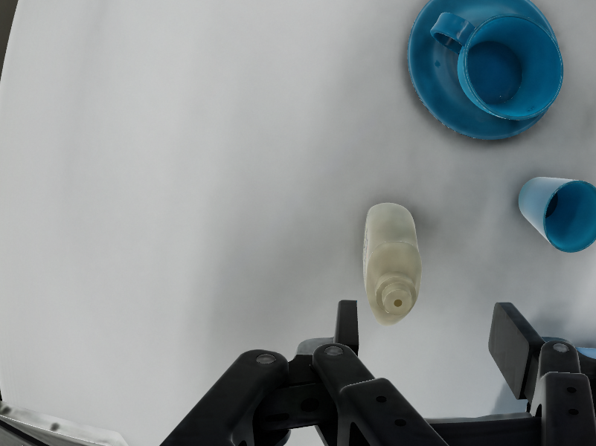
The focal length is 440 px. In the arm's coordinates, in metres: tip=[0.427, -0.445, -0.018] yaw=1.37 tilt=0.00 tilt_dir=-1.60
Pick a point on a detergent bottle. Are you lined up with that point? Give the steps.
Detergent bottle: at (395, 267)
Going straight down, the gripper lands at: (412, 288)
Error right in the image ≈ -0.008 m
Error up in the image ≈ 0.008 m
Image right, in the arm's axes = (cos(yaw), sin(yaw)) = (cos(1.37), sin(1.37)) = (0.199, 0.980)
Image up, in the arm's axes = (-sin(yaw), cos(yaw)) = (-0.980, 0.199)
Move = error right · image right + error up · image up = -0.008 · (0.199, 0.980) + 0.008 · (-0.980, 0.199) = (-0.009, -0.006) m
Goal = tip + move = (0.427, -0.445) + (-0.009, -0.006) = (0.418, -0.451) m
Length of the move = √((-0.009)² + (-0.006)²) = 0.011 m
Lined up (within 0.02 m)? 0.011 < 0.02, so yes
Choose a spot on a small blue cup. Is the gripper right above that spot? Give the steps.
Small blue cup: at (551, 214)
Going straight down, the gripper lands at: (412, 288)
Error right in the image ≈ 0.105 m
Error up in the image ≈ 0.021 m
Image right, in the arm's axes = (cos(yaw), sin(yaw)) = (cos(1.37), sin(1.37)) = (0.199, 0.980)
Image up, in the arm's axes = (-sin(yaw), cos(yaw)) = (-0.980, 0.199)
Move = error right · image right + error up · image up = 0.105 · (0.199, 0.980) + 0.021 · (-0.980, 0.199) = (0.000, 0.107) m
Goal = tip + move = (0.427, -0.445) + (0.000, 0.107) = (0.427, -0.338) m
Length of the move = √(0.000² + 0.107²) = 0.107 m
Lined up (within 0.02 m)? 0.107 ≥ 0.02, so no
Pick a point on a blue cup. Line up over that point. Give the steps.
Blue cup: at (524, 58)
Going straight down, the gripper lands at: (412, 288)
Error right in the image ≈ 0.074 m
Error up in the image ≈ 0.120 m
Image right, in the arm's axes = (cos(yaw), sin(yaw)) = (cos(1.37), sin(1.37)) = (0.199, 0.980)
Image up, in the arm's axes = (-sin(yaw), cos(yaw)) = (-0.980, 0.199)
Move = error right · image right + error up · image up = 0.074 · (0.199, 0.980) + 0.120 · (-0.980, 0.199) = (-0.103, 0.096) m
Goal = tip + move = (0.427, -0.445) + (-0.103, 0.096) = (0.324, -0.349) m
Length of the move = √((-0.103)² + 0.096²) = 0.141 m
Lined up before the move (within 0.02 m)? 0.141 ≥ 0.02, so no
